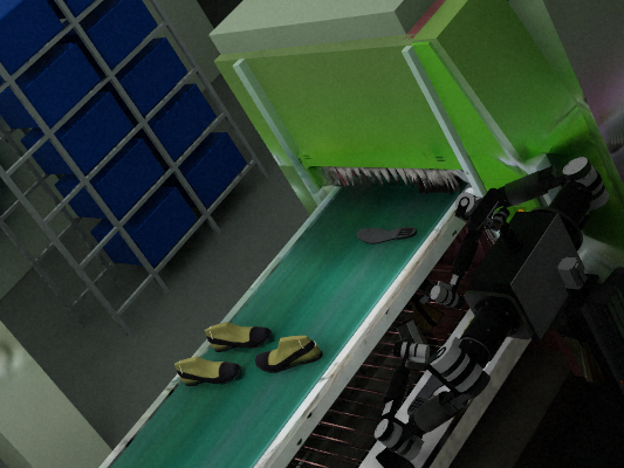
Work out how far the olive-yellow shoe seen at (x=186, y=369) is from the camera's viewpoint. approximately 4.15 m
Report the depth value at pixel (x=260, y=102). approximately 4.60 m
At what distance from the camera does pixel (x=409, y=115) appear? approximately 4.15 m
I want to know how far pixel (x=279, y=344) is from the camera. approximately 3.95 m
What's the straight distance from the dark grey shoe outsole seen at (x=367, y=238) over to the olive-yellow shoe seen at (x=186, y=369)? approximately 0.86 m
